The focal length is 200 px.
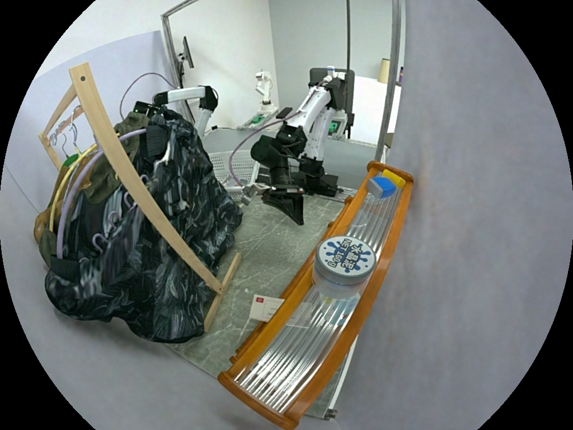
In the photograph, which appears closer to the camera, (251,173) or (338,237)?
(338,237)

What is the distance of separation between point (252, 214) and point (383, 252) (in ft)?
1.800

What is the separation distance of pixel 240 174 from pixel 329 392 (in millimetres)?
902

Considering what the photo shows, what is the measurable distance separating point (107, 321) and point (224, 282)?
1.171 ft

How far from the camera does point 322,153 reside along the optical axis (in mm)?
681

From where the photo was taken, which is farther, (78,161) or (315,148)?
(315,148)

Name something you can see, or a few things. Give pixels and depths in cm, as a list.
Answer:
- blue block (377, 187): 33.3 cm
- wooden clothes rack (109, 138): 16.1 cm
- yellow hanger (91, 149): 24.6 cm
- lilac hanger (65, 211): 14.6 cm

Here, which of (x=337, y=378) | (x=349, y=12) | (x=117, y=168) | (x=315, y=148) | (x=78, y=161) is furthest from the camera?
(x=349, y=12)

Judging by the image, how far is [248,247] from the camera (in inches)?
25.32

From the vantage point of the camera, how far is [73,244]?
0.610 feet

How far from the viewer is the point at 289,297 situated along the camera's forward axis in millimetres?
239

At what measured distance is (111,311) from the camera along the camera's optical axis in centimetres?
19.4

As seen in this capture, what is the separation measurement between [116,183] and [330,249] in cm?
42.0

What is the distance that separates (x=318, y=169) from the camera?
2.248 feet

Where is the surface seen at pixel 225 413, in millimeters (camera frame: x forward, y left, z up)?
(221, 112, -365)

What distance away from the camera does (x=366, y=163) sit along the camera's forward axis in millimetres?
915

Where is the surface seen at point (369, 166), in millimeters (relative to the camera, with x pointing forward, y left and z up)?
(414, -187, 110)

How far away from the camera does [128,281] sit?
0.228 metres
